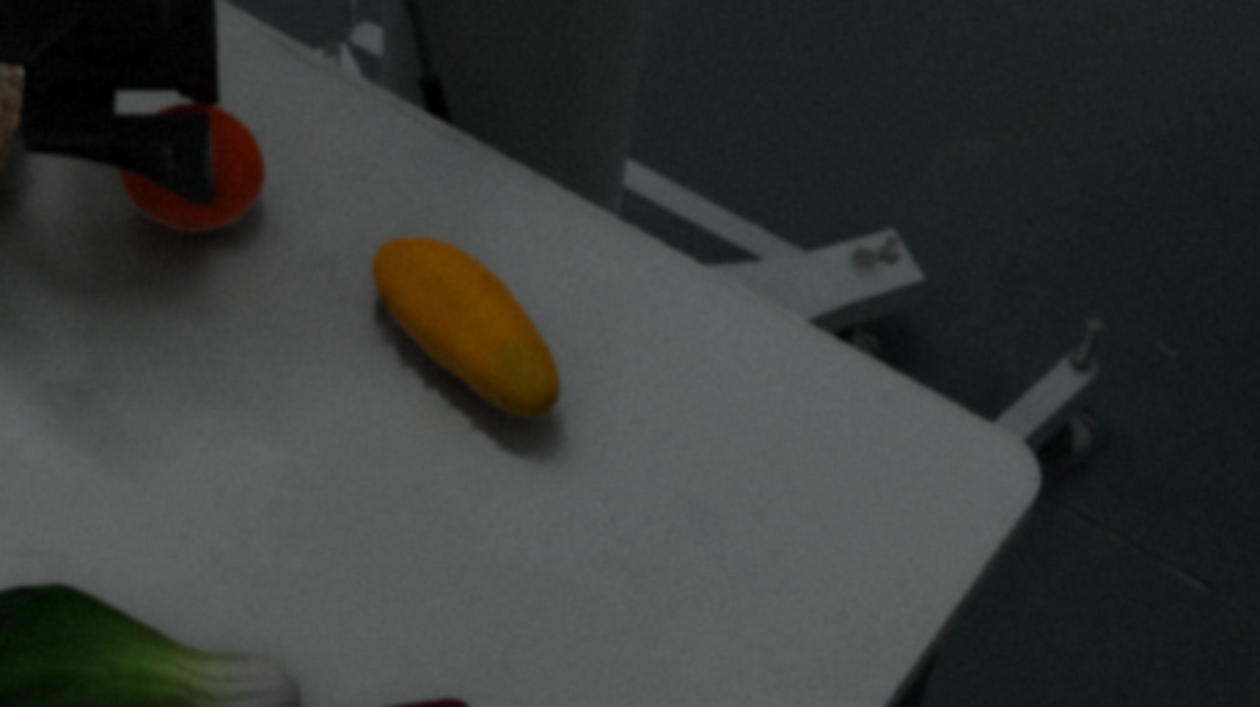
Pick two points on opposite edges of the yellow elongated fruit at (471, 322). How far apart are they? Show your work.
Actual size ≈ 5.6 cm
Endpoints: (434, 360), (506, 288)
Apparent size = √((506 - 434)² + (360 - 288)²) = 102 px
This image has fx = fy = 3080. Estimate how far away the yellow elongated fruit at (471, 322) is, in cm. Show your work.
Distance from the camera = focal length × actual size / apparent size = 3080 × 5.6 / 102 = 169.1 cm
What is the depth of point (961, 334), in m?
2.72
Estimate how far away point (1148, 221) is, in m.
2.81
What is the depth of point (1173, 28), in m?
2.96
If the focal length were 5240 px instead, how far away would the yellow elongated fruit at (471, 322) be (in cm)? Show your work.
Distance from the camera = focal length × actual size / apparent size = 5240 × 5.6 / 102 = 287.7 cm
